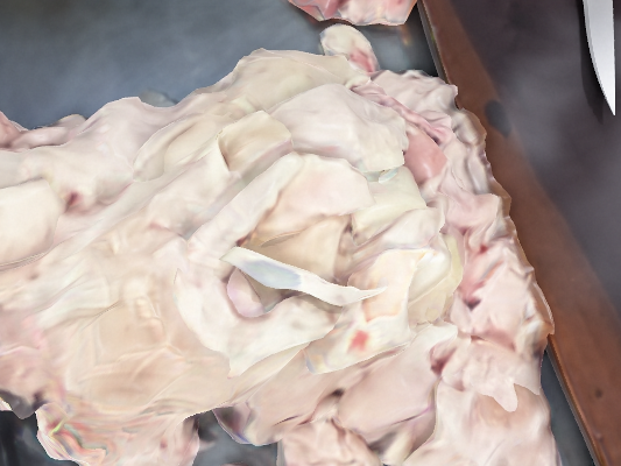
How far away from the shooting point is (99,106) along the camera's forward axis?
470mm

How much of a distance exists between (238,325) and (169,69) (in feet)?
0.769

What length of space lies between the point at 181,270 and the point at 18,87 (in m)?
0.256

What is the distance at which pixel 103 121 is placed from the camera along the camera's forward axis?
14.34 inches

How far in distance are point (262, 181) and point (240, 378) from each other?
0.330 ft

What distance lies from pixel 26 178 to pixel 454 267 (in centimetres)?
23.9

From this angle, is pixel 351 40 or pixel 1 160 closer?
pixel 1 160

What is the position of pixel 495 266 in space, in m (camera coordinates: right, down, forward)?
(0.108, 0.019, 0.379)

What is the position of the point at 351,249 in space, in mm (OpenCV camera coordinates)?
(20, 8, 326)

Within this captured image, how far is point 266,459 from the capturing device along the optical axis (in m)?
0.407

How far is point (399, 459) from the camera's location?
0.389 m

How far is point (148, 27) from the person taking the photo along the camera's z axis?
478 millimetres

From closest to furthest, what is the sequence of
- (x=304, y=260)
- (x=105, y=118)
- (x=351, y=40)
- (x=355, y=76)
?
(x=304, y=260) < (x=105, y=118) < (x=355, y=76) < (x=351, y=40)

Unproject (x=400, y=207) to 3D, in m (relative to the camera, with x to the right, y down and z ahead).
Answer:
(0.044, -0.012, 0.322)

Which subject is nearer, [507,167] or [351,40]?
[507,167]

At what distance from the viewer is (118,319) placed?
0.313m

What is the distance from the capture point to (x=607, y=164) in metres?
0.385

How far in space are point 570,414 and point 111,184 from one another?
0.981 feet

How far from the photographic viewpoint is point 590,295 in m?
0.372

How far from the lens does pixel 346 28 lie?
0.457 meters

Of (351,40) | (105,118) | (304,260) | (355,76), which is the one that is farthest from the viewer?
(351,40)

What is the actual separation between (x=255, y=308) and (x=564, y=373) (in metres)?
0.185
